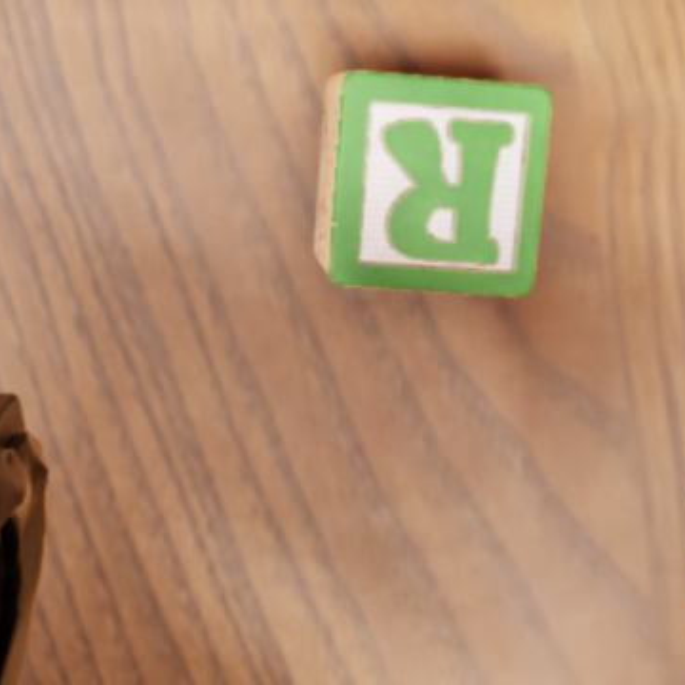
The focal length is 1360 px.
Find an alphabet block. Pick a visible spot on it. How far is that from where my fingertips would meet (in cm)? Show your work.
Where the fingertips would meet: at (375, 469), depth ≈ 13.8 cm
Alphabet block: at (419, 145), depth ≈ 18.8 cm
Forward = object depth - fingertip depth = 18.8 - 13.8 = 5.0 cm
Right of the fingertips ≈ 0.6 cm
Down from the fingertips ≈ -4.0 cm
Distance = sqrt(forward^2 + right^2 + down^2) = sqrt(5.0^2 + 0.6^2 + (-4.0)^2) = 6.4 cm
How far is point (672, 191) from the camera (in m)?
0.225
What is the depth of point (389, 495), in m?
0.228
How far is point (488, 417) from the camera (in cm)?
22.8
